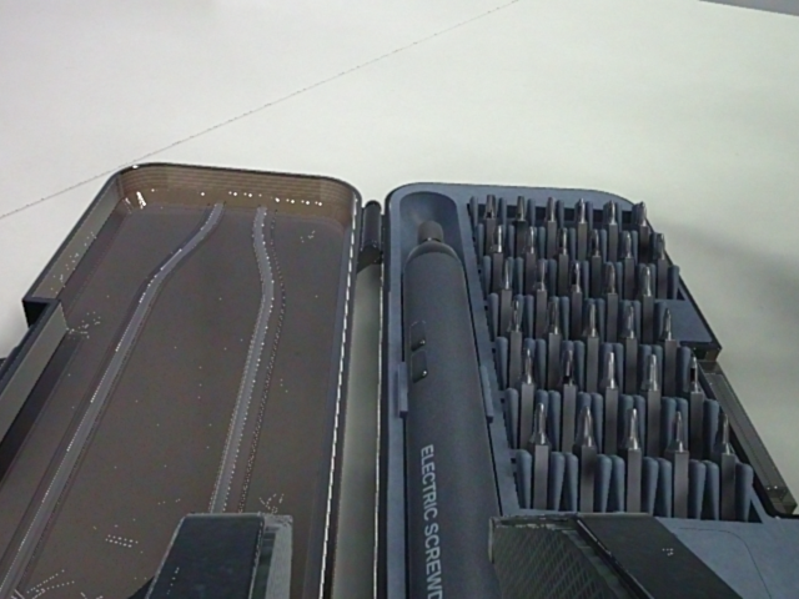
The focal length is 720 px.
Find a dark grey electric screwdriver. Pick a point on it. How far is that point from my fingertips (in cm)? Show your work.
Where the fingertips would meet: pixel (392, 532), depth ≈ 9.3 cm
Dark grey electric screwdriver: pixel (438, 424), depth ≈ 13.6 cm
Ahead = object depth - fingertip depth = 13.6 - 9.3 = 4.3 cm
Right of the fingertips ≈ 1.2 cm
Down from the fingertips ≈ -0.7 cm
Total distance = sqrt(ahead^2 + right^2 + down^2) = sqrt(4.3^2 + 1.2^2 + (-0.7)^2) = 4.5 cm
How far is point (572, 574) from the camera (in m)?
0.061
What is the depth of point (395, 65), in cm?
38.4
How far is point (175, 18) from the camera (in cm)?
45.1
